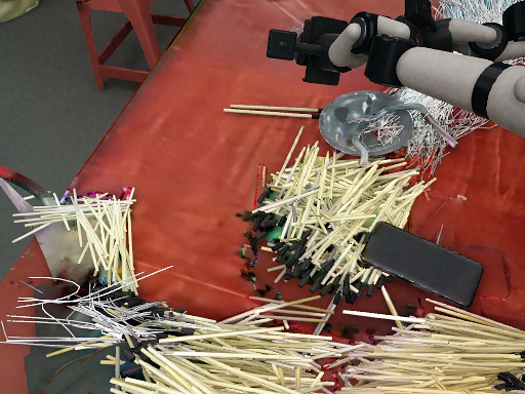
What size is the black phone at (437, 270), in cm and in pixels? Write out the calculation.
Real size: about 17.2 cm
Edge pixels: (368, 239), (477, 288)
Size in the image = sqrt((477 - 368)^2 + (288 - 239)^2) = 120 px
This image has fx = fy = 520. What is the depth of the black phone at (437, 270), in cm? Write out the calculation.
Distance = focal length * real size / size in the image = 520 * 17.2 / 120 = 74.5 cm
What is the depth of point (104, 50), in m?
2.182
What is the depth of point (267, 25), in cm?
124.5
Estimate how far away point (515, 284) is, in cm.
76.2
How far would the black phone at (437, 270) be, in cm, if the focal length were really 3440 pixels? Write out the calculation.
Distance = focal length * real size / size in the image = 3440 * 17.2 / 120 = 493.1 cm
